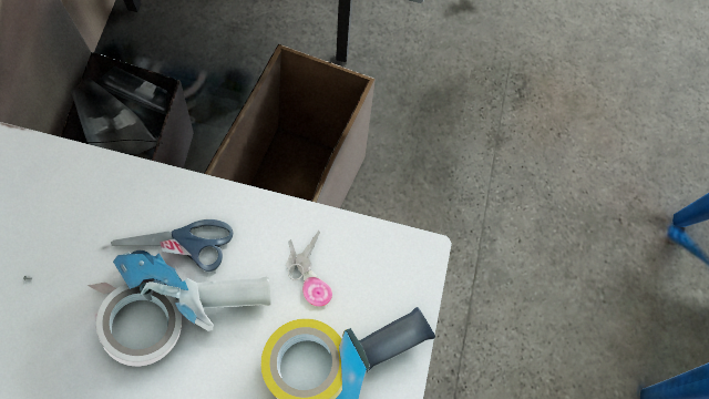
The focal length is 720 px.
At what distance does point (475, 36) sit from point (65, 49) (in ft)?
3.682

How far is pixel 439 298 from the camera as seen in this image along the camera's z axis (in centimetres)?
107.4

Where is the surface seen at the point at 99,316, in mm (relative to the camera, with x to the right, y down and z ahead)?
(-345, 158, 968)

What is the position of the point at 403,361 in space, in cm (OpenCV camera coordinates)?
(7.2, 23.5, 104.0)

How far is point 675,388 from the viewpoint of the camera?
159.8 cm

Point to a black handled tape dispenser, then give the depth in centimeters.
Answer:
[353,353], 98.0 centimeters

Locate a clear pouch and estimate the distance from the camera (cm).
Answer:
(103, 118), 160.5 cm

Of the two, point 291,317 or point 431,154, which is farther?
point 431,154

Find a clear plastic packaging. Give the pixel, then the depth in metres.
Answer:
(119, 81), 1.648 metres

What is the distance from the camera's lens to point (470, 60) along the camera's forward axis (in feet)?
6.759

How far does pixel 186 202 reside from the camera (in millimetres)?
1083

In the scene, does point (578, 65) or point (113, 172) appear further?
point (578, 65)

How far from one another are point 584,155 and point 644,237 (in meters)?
0.271

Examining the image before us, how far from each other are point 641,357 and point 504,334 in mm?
353

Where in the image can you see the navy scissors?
(194, 251)

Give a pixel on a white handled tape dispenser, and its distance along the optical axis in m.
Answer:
(193, 295), 0.986 m

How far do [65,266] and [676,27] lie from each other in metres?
1.871

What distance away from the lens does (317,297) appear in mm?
1051

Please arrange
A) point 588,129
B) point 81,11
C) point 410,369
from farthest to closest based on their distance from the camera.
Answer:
point 588,129 → point 81,11 → point 410,369

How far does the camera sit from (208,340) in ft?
3.358

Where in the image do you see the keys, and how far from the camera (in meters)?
(311,288), 1.054 meters

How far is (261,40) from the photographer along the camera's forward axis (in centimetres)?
203.8

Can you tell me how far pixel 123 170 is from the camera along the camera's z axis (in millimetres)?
1090
